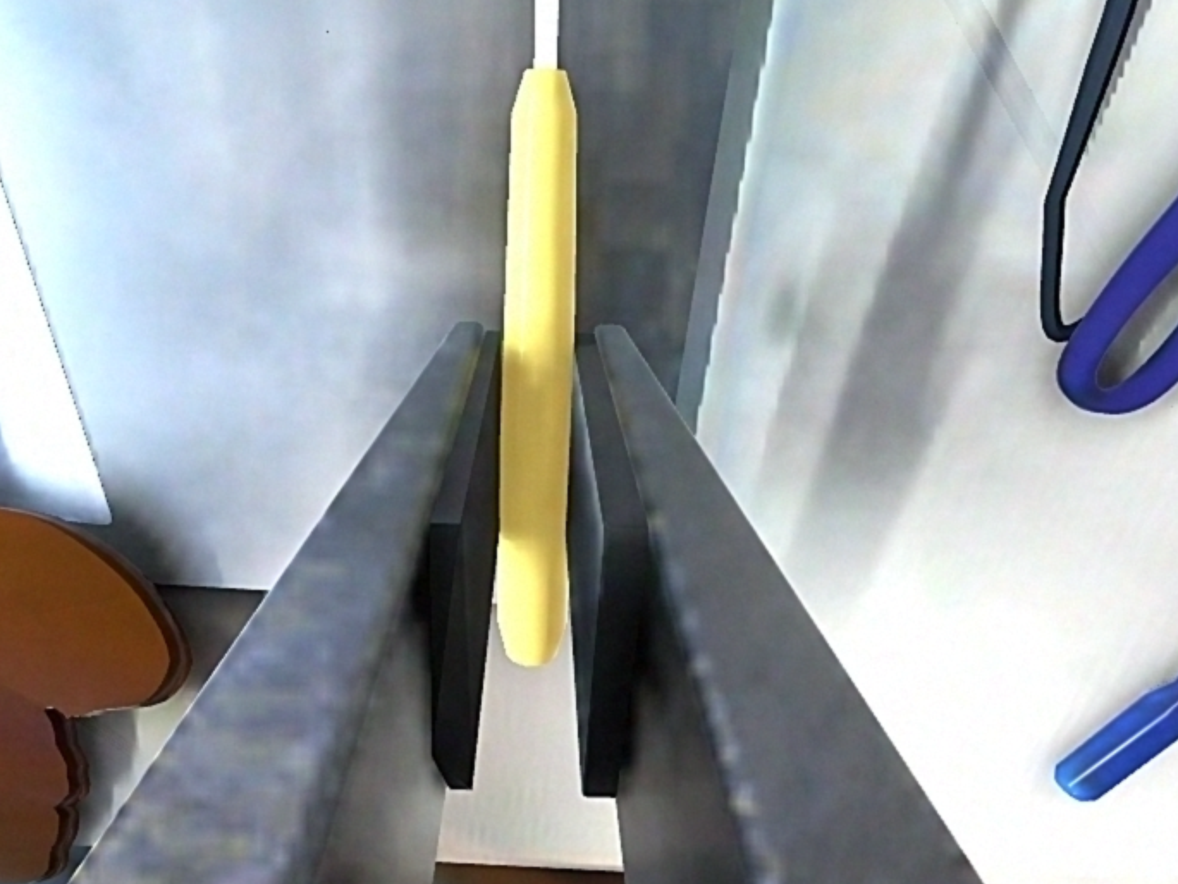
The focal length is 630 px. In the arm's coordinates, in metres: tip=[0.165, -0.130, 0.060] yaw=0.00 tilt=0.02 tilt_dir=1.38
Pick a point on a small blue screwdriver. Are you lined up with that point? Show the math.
Small blue screwdriver: pixel (1159, 724)
Where the gripper would land: (537, 359)
Gap right in the image: about 0.163 m
Gap up in the image: about -0.092 m
Image right, in the arm's axes = (cos(yaw), sin(yaw)) = (cos(0.00), sin(0.00)) = (1.000, 0.000)
Image up, in the arm's axes = (-sin(yaw), cos(yaw)) = (0.000, 1.000)
Move = gap right * image right + gap up * image up = 0.163 * (1.000, 0.000) + (-0.092) * (0.000, 1.000) = (0.163, -0.092) m
Goal = tip + move = (0.165, -0.130) + (0.163, -0.092) = (0.328, -0.222) m
Length of the move = sqrt(0.163^2 + (-0.092)^2) = 0.187 m
Lined up (within 0.02 m)? 0.187 >= 0.02, so no
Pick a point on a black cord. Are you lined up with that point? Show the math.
Black cord: pixel (1098, 69)
Where the gripper would land: (537, 359)
Gap right in the image: about 0.091 m
Gap up in the image: about 0.049 m
Image right, in the arm's axes = (cos(yaw), sin(yaw)) = (cos(0.00), sin(0.00)) = (1.000, 0.000)
Image up, in the arm's axes = (-sin(yaw), cos(yaw)) = (0.000, 1.000)
Move = gap right * image right + gap up * image up = 0.091 * (1.000, 0.000) + 0.049 * (0.000, 1.000) = (0.091, 0.049) m
Goal = tip + move = (0.165, -0.130) + (0.091, 0.049) = (0.256, -0.081) m
Length of the move = sqrt(0.091^2 + 0.049^2) = 0.103 m
Lined up (within 0.02 m)? 0.103 >= 0.02, so no
